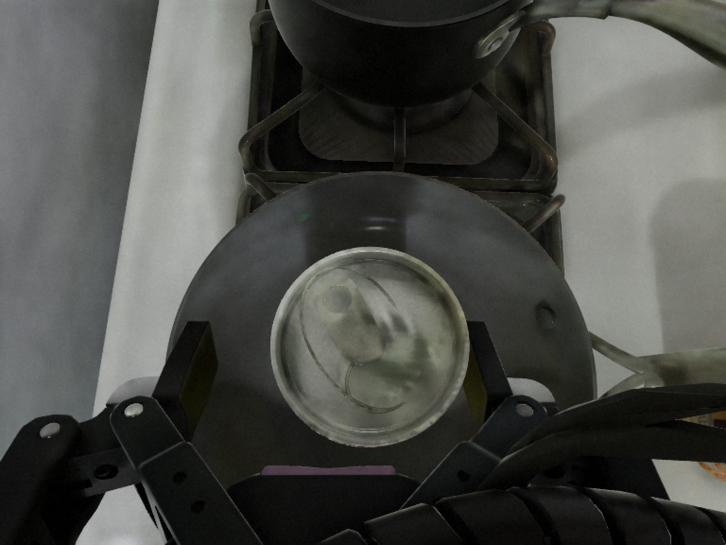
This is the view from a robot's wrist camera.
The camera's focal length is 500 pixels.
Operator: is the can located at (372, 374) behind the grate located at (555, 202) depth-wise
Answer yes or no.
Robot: No
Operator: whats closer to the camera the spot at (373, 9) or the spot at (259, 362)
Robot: spot at (259, 362)
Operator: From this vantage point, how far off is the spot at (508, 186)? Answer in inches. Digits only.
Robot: 13.4
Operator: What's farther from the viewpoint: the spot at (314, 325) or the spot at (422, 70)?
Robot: spot at (422, 70)
